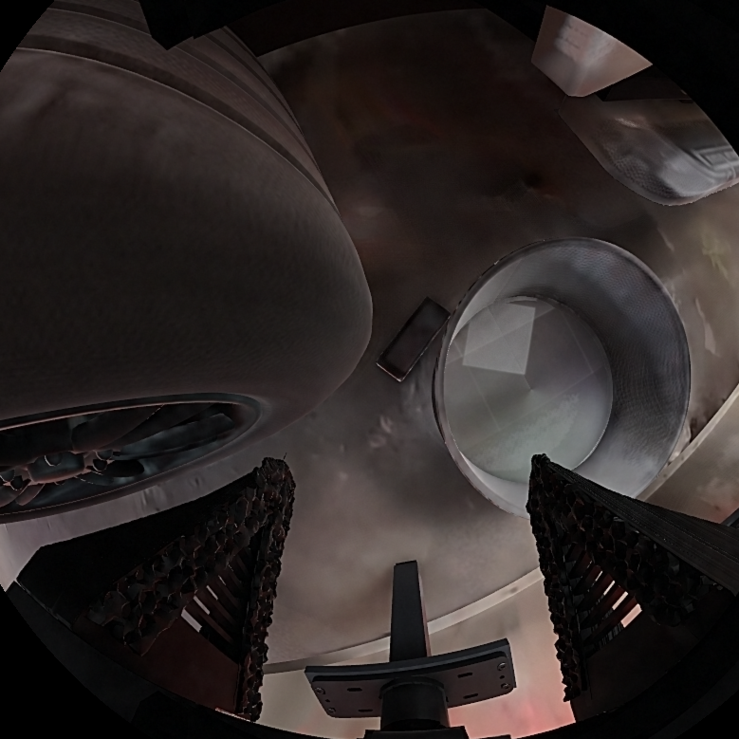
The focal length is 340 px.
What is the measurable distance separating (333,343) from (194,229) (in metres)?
0.131

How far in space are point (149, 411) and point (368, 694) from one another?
0.336 metres

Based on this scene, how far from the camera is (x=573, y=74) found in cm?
7.2

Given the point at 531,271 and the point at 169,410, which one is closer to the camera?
the point at 169,410

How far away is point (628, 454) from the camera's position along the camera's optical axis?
31.0cm

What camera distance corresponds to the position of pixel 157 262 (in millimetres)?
79

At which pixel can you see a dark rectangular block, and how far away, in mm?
[413,341], 570 mm

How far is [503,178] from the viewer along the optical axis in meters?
0.621

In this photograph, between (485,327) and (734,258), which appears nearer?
(485,327)

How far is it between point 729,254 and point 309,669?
52.52 inches

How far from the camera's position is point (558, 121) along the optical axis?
0.629 m

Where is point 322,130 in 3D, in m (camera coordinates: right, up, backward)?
(-0.139, 0.588, -0.683)

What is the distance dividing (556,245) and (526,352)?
0.163 m

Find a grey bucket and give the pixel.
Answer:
[618, 410]

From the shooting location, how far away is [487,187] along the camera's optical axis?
2.040ft

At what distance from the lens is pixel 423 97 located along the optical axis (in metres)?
0.673

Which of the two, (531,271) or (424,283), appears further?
(424,283)

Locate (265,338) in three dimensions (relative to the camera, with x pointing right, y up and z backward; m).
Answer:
(-0.046, 0.013, -0.143)

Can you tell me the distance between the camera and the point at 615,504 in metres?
0.052
